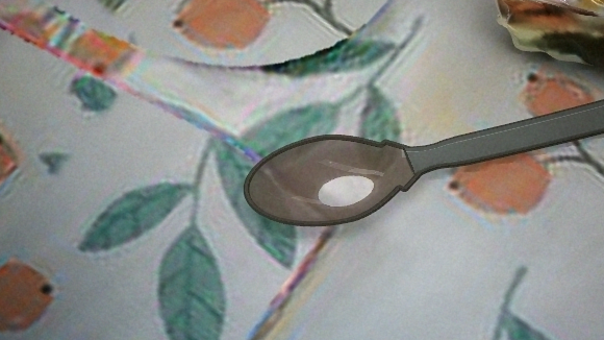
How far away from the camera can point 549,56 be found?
59.5 centimetres

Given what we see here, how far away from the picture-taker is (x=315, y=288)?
1.804 ft

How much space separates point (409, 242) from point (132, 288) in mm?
79

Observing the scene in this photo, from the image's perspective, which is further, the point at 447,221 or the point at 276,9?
the point at 276,9

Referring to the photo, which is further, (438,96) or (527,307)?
(438,96)

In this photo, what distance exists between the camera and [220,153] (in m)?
0.576

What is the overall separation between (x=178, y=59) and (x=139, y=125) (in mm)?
27

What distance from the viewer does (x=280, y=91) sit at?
0.589 m

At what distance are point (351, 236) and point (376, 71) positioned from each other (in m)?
0.059

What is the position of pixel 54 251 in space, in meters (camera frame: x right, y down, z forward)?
(-0.070, 0.023, 0.558)

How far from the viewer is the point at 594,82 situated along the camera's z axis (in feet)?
1.933

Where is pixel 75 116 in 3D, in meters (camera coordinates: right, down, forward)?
(-0.067, -0.016, 0.585)

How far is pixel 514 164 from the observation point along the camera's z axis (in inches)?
22.55

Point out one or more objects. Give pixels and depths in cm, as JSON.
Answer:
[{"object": "spoon", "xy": [287, 185], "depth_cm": 56.6}]

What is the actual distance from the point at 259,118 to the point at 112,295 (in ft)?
0.239

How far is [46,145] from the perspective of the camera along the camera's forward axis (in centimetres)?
57.9

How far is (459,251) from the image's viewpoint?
1.824ft
